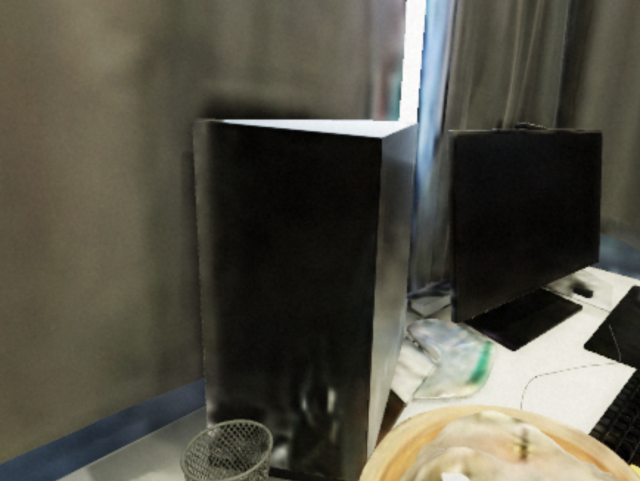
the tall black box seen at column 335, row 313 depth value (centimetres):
51.5
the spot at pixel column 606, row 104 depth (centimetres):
109.9
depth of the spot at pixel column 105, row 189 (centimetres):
48.7
